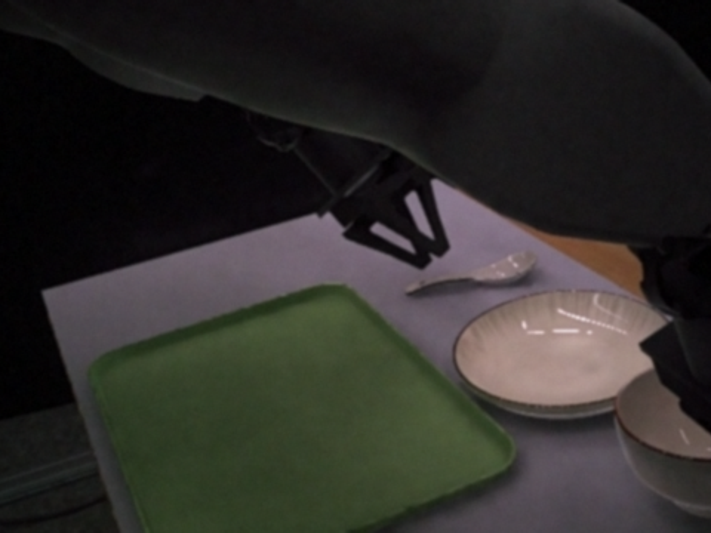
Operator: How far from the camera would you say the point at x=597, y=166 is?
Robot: The camera is 39.5 cm from the point at x=597, y=166.
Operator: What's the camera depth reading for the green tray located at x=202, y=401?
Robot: Looks like 88.6 cm.
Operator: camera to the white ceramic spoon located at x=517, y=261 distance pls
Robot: That's 102.3 cm.
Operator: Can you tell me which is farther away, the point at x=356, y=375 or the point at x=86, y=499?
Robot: The point at x=86, y=499 sits farther back.
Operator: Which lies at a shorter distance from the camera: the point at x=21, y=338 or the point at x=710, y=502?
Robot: It looks like the point at x=710, y=502 is nearer.
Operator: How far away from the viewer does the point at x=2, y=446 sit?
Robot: It's about 206.7 cm away.
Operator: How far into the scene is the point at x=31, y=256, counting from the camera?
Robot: It's roughly 205.0 cm from the lens.
